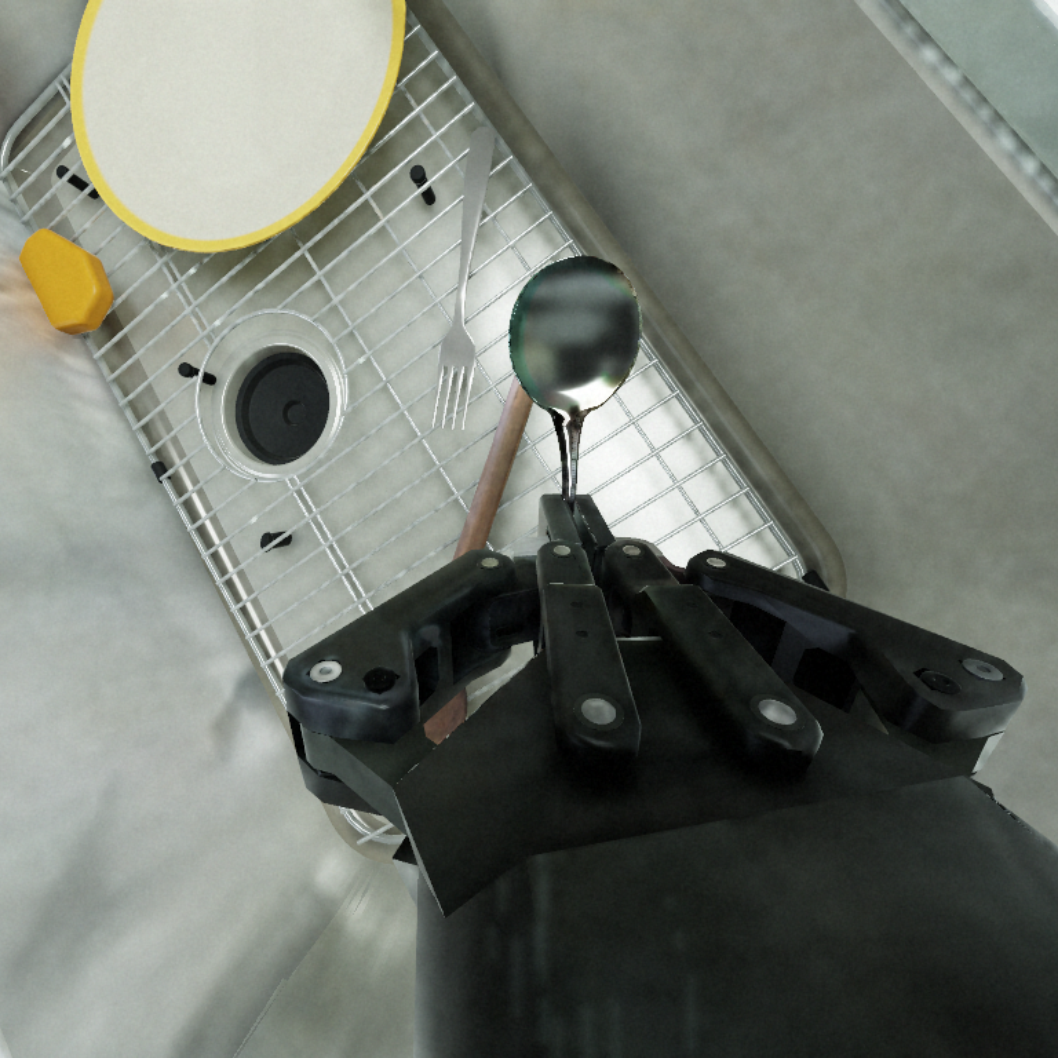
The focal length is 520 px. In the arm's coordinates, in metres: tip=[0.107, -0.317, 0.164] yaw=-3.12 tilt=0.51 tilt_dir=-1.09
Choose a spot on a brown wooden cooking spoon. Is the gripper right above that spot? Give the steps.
Brown wooden cooking spoon: at (499, 466)
Going straight down, the gripper lands at: (579, 525)
Gap right in the image ≈ -0.049 m
Gap up in the image ≈ 0.037 m
Image right, in the arm's axes = (cos(yaw), sin(yaw)) = (cos(-3.12), sin(-3.12)) = (-1.000, -0.022)
Image up, in the arm's axes = (-sin(yaw), cos(yaw)) = (0.022, -1.000)
Move = gap right * image right + gap up * image up = -0.049 * (-1.000, -0.022) + 0.037 * (0.022, -1.000) = (0.050, -0.036) m
Target = tip + move = (0.107, -0.317) + (0.050, -0.036) = (0.157, -0.353) m
Length of the move = sqrt(0.050^2 + (-0.036)^2) = 0.062 m
Lined up (within 0.02 m)? 0.062 >= 0.02, so no
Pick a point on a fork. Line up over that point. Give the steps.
Fork: at (462, 350)
Going straight down, the gripper lands at: (579, 525)
Gap right in the image ≈ -0.075 m
Gap up in the image ≈ 0.115 m
Image right, in the arm's axes = (cos(yaw), sin(yaw)) = (cos(-3.12), sin(-3.12)) = (-1.000, -0.022)
Image up, in the arm's axes = (-sin(yaw), cos(yaw)) = (0.022, -1.000)
Move = gap right * image right + gap up * image up = -0.075 * (-1.000, -0.022) + 0.115 * (0.022, -1.000) = (0.078, -0.113) m
Target = tip + move = (0.107, -0.317) + (0.078, -0.113) = (0.185, -0.430) m
Length of the move = sqrt(0.078^2 + (-0.113)^2) = 0.137 m
Already lined up (within 0.02 m)? 0.137 >= 0.02, so no
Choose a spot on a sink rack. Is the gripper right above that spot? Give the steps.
Sink rack: at (159, 473)
Going straight down, the gripper lands at: (579, 525)
Gap right in the image ≈ -0.322 m
Gap up in the image ≈ 0.040 m
Image right, in the arm's axes = (cos(yaw), sin(yaw)) = (cos(-3.12), sin(-3.12)) = (-1.000, -0.022)
Image up, in the arm's axes = (-sin(yaw), cos(yaw)) = (0.022, -1.000)
Move = gap right * image right + gap up * image up = -0.322 * (-1.000, -0.022) + 0.040 * (0.022, -1.000) = (0.323, -0.033) m
Target = tip + move = (0.107, -0.317) + (0.323, -0.033) = (0.430, -0.350) m
Length of the move = sqrt(0.323^2 + (-0.033)^2) = 0.325 m
Lined up (within 0.02 m)? 0.325 >= 0.02, so no
